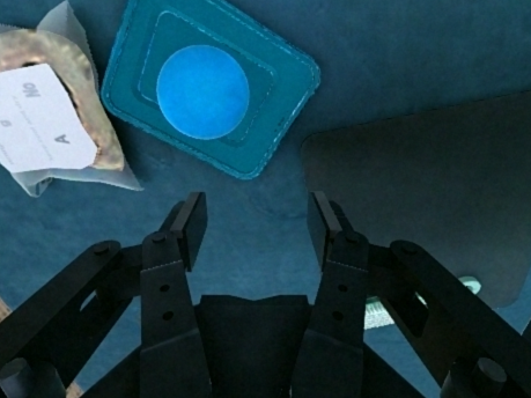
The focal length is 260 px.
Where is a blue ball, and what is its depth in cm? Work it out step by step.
Pixel: (220, 90)
Opposite edges: (202, 45), (202, 138)
Span in pixels = 138 − 45 = 93 px
Actual span ≈ 5.8 cm
Depth = focal length × actual span / span in pixels = 260 × 5.8 / 93 = 16.2 cm
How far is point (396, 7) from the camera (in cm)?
19.1
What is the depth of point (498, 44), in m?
0.203
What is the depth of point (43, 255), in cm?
30.1
